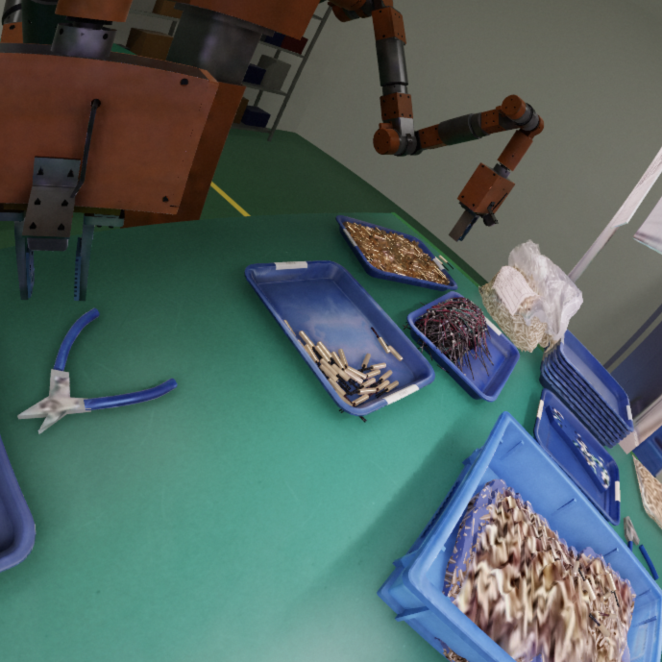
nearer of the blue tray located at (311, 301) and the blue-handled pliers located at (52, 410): the blue-handled pliers
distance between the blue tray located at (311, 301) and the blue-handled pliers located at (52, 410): 323 millimetres
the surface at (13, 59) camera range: 107 millimetres
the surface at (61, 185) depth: 168 millimetres
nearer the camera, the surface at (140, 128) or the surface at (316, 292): the surface at (140, 128)
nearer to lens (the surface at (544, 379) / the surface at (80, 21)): the surface at (80, 21)
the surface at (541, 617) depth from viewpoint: 237 millimetres
